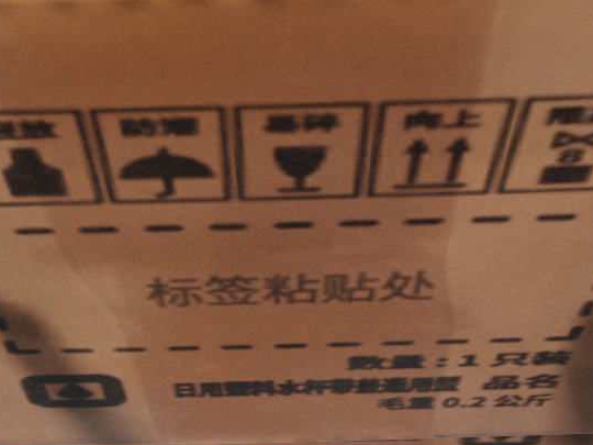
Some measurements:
- Pixel <188, 98> from pixel <77, 153>, distance? Measure in centimetres. Leave out the unit.
= 1.6
- What depth does the camera see pixel <77, 153> at? Measure in centimetres. Leave out the unit.
= 11.8
- Pixel <188, 98> — depth? Measure in centimetres. Leave out the unit.
= 11.0
